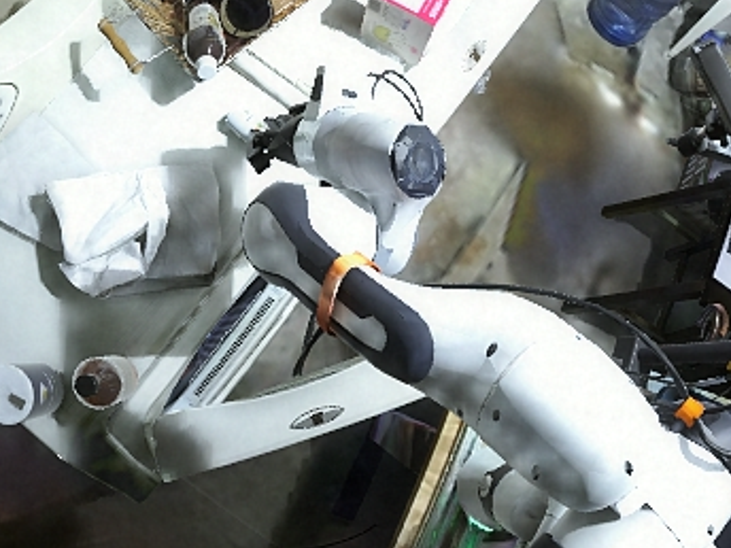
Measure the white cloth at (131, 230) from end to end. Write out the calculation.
Real size ≈ 23.7 cm
Edge pixels: (61, 239), (218, 221)
Size in the image = √((218 - 61)² + (239 - 221)²) = 158 px
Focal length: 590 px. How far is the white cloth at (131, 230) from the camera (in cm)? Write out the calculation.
Depth = focal length × real size / size in the image = 590 × 23.7 / 158 = 88.5 cm
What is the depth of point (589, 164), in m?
2.009
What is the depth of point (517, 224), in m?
1.931
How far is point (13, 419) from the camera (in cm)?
70.6
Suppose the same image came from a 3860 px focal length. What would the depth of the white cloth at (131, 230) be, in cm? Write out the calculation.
Depth = focal length × real size / size in the image = 3860 × 23.7 / 158 = 579.0 cm
